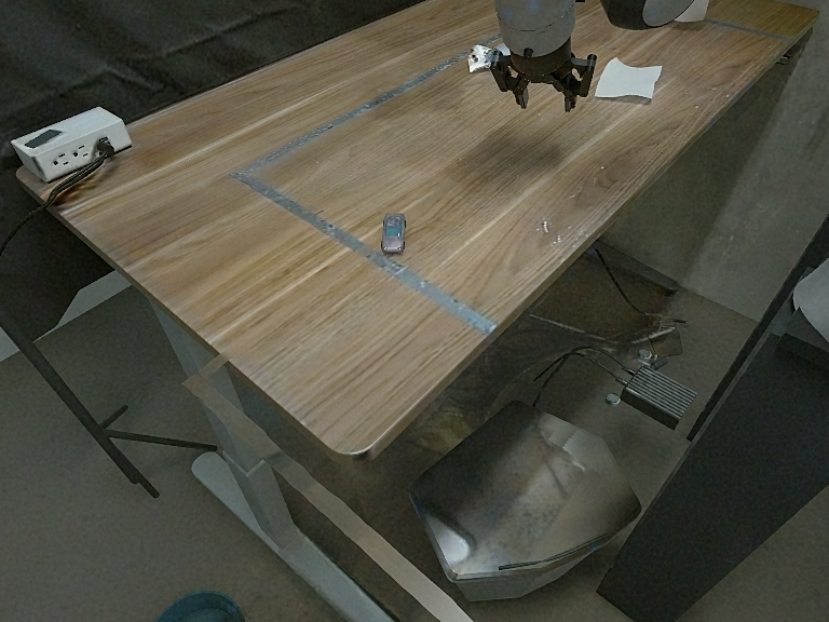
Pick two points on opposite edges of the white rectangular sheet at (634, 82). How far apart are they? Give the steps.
True size ≈ 9.5 cm
Opposite edges: (601, 75), (653, 86)
Apparent size = sqrt((653 - 601)^2 + (86 - 75)^2) = 53 px
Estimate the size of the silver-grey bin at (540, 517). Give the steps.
True size ≈ 40.5 cm
Opposite edges: (438, 558), (603, 440)
Apparent size = sqrt((603 - 438)^2 + (558 - 440)^2) = 203 px
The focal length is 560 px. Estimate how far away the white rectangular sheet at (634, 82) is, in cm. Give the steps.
Depth = focal length * true size / apparent size = 560 * 9.5 / 53 = 100.4 cm
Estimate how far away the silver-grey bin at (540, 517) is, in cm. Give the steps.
Depth = focal length * true size / apparent size = 560 * 40.5 / 203 = 111.7 cm
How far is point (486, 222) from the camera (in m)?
0.749
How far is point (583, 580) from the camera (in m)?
1.258
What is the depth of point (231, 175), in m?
0.834
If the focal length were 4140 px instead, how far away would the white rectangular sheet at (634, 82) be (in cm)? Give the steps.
Depth = focal length * true size / apparent size = 4140 * 9.5 / 53 = 742.1 cm
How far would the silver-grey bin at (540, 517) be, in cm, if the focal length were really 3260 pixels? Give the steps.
Depth = focal length * true size / apparent size = 3260 * 40.5 / 203 = 650.4 cm
